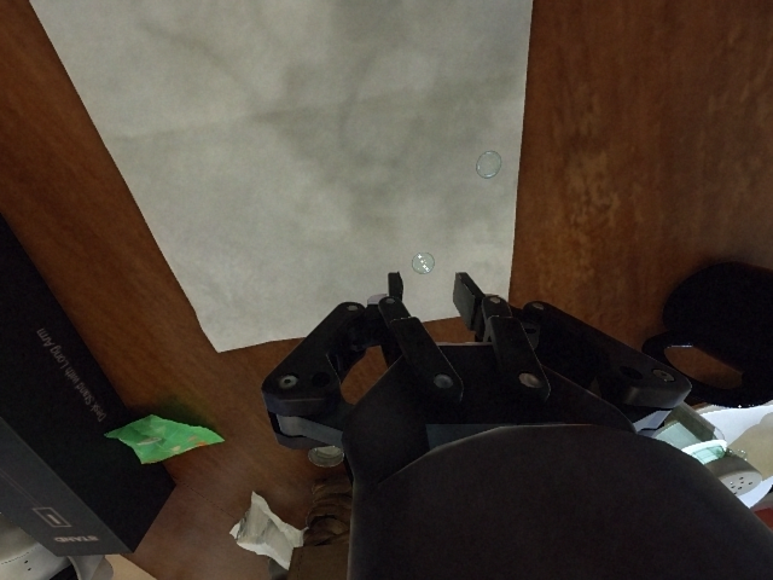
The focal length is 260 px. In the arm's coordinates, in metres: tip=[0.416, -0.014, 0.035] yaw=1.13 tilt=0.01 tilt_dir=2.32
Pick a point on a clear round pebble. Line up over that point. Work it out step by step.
Clear round pebble: at (486, 166)
Where the gripper would land: (417, 265)
Error right in the picture ≈ 0.043 m
Error up in the picture ≈ 0.073 m
Picture right, in the arm's axes = (cos(yaw), sin(yaw)) = (cos(1.13), sin(1.13)) = (0.427, 0.904)
Picture up, in the arm's axes = (-sin(yaw), cos(yaw)) = (-0.904, 0.427)
Move = error right × picture right + error up × picture up = 0.043 × (0.427, 0.904) + 0.073 × (-0.904, 0.427) = (-0.048, 0.070) m
New position = tip + move = (0.416, -0.014) + (-0.048, 0.070) = (0.368, 0.056) m
Distance to move = √((-0.048)² + 0.070²) = 0.085 m
Lined up before moving (within 0.02 m)? 0.085 ≥ 0.02, so no
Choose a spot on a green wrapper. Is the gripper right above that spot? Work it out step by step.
Green wrapper: at (146, 433)
Where the gripper would land: (417, 265)
Error right in the picture ≈ -0.272 m
Error up in the picture ≈ -0.179 m
Picture right, in the arm's axes = (cos(yaw), sin(yaw)) = (cos(1.13), sin(1.13)) = (0.427, 0.904)
Picture up, in the arm's axes = (-sin(yaw), cos(yaw)) = (-0.904, 0.427)
Move = error right × picture right + error up × picture up = -0.272 × (0.427, 0.904) + (-0.179) × (-0.904, 0.427) = (0.046, -0.322) m
New position = tip + move = (0.416, -0.014) + (0.046, -0.322) = (0.462, -0.336) m
Distance to move = √(0.046² + (-0.322)²) = 0.325 m
Lined up (within 0.02 m)? 0.325 ≥ 0.02, so no
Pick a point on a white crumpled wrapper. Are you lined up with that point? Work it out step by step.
White crumpled wrapper: at (255, 527)
Where the gripper would land: (417, 265)
Error right in the picture ≈ -0.196 m
Error up in the picture ≈ -0.360 m
Picture right, in the arm's axes = (cos(yaw), sin(yaw)) = (cos(1.13), sin(1.13)) = (0.427, 0.904)
Picture up, in the arm's axes = (-sin(yaw), cos(yaw)) = (-0.904, 0.427)
Move = error right × picture right + error up × picture up = -0.196 × (0.427, 0.904) + (-0.360) × (-0.904, 0.427) = (0.242, -0.331) m
New position = tip + move = (0.416, -0.014) + (0.242, -0.331) = (0.658, -0.345) m
Distance to move = √(0.242² + (-0.331)²) = 0.410 m
Lined up (within 0.02 m)? 0.410 ≥ 0.02, so no
